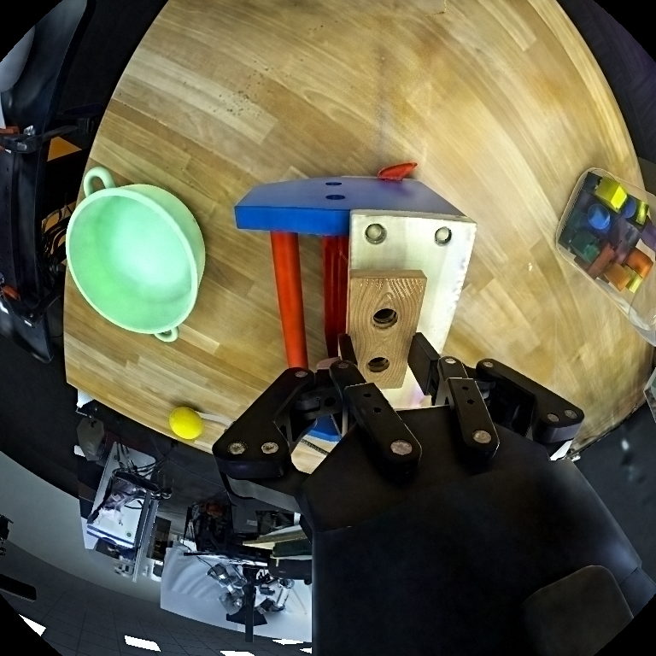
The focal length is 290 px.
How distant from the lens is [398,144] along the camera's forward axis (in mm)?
209

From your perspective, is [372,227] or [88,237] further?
[88,237]

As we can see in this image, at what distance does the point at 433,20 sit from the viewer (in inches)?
5.09

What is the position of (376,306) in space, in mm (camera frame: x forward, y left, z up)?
(151, -25, 11)

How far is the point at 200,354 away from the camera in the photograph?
36.7cm

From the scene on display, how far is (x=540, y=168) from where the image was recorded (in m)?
0.208

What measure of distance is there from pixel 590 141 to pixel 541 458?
0.344m

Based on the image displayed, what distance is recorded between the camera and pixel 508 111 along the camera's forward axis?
177 mm

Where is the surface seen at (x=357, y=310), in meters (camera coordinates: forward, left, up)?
(0.152, -0.016, 0.009)

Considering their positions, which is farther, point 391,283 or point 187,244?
point 187,244

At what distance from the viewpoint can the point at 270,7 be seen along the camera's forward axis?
4.91 inches

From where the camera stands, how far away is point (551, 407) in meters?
0.087

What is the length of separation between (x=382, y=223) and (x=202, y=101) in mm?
196

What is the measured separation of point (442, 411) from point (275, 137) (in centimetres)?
23.4

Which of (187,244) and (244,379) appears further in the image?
(244,379)

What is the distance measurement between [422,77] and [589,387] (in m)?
0.696

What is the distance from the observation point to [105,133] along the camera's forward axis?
0.581 ft
